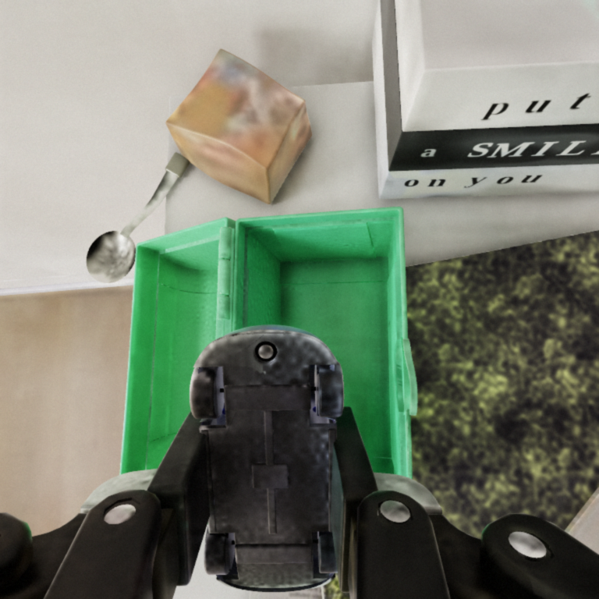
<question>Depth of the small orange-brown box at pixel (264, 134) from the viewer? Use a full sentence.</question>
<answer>The distance from the camera to the small orange-brown box at pixel (264, 134) comes out to 0.212 metres.</answer>
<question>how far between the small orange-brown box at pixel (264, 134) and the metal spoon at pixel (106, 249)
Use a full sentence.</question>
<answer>The small orange-brown box at pixel (264, 134) and the metal spoon at pixel (106, 249) are 0.125 metres apart.</answer>
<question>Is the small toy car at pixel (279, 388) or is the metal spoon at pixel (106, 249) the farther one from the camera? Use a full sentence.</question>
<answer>Of the small toy car at pixel (279, 388) and the metal spoon at pixel (106, 249), the more distant from the viewpoint is the metal spoon.</answer>
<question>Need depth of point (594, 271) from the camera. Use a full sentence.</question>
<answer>From the viewpoint of this photo, point (594, 271) is 0.212 metres away.</answer>
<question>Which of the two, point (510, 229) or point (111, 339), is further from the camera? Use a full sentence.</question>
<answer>Comparing point (510, 229) with point (111, 339), the object at greater depth is point (111, 339).</answer>
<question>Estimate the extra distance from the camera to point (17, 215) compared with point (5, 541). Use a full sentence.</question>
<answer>How much farther point (17, 215) is than point (5, 541) from the camera: 0.440 metres.</answer>
